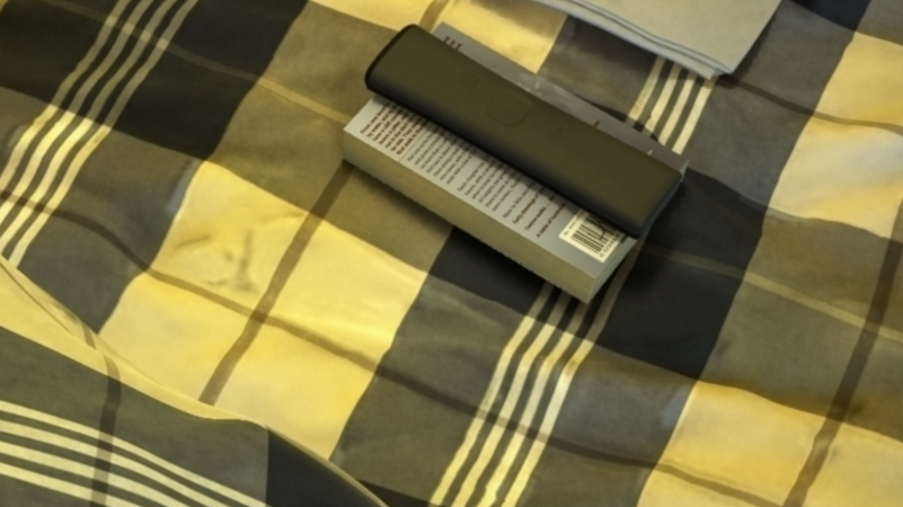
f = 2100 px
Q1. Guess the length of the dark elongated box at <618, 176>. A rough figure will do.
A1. roughly 19 cm

